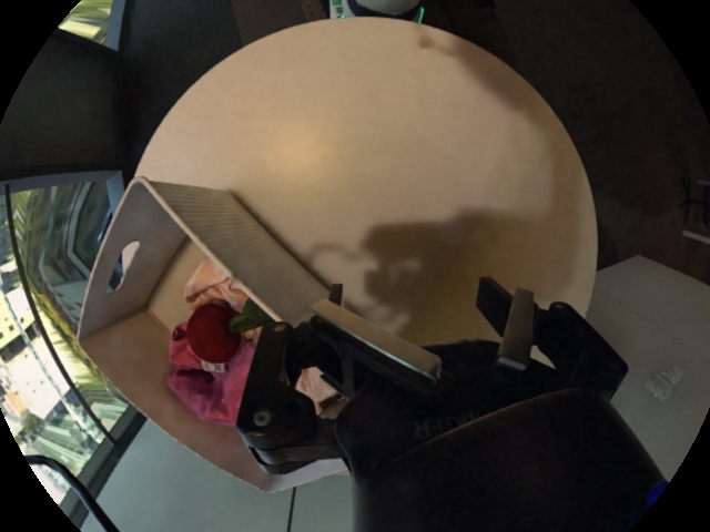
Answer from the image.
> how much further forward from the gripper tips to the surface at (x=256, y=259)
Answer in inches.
3 in
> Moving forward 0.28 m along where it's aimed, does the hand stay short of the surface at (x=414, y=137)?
Nope
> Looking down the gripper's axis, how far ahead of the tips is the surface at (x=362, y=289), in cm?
17 cm
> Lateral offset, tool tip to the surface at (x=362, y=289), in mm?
Left 25 mm
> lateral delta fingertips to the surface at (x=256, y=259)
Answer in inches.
Left 5 in
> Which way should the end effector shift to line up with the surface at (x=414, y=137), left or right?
Right
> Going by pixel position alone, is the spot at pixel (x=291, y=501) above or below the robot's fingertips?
Below
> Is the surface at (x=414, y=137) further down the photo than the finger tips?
Nope
